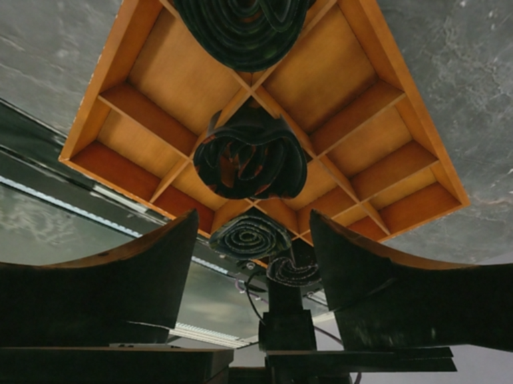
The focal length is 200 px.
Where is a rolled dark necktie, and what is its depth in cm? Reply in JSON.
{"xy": [284, 169], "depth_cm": 20.6}
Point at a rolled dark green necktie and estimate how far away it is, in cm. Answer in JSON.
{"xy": [286, 21], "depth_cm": 10.7}
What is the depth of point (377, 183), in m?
0.231
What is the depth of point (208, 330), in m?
0.691
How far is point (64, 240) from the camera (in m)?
0.355
